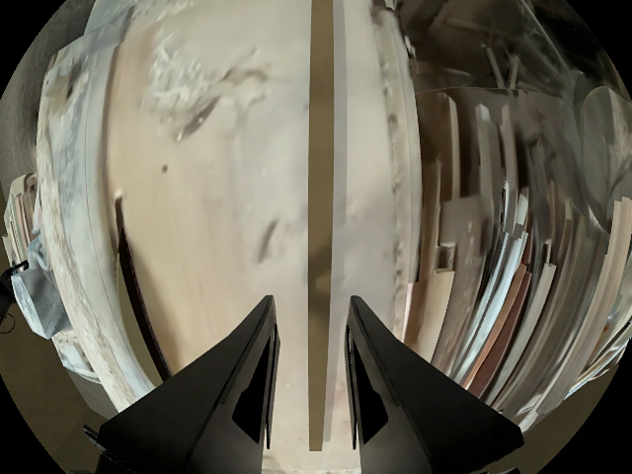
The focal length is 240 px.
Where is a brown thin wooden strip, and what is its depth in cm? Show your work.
Location: (316, 180)
Endpoints: (308, 225), (332, 225)
Span in pixels = 332 - 308 = 24 px
Actual span ≈ 1.1 cm
Distance from the camera = focal length × actual span / span in pixels = 240 × 1.1 / 24 = 11.0 cm
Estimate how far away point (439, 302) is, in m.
0.201
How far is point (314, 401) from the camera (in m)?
0.129
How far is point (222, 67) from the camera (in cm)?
9.7
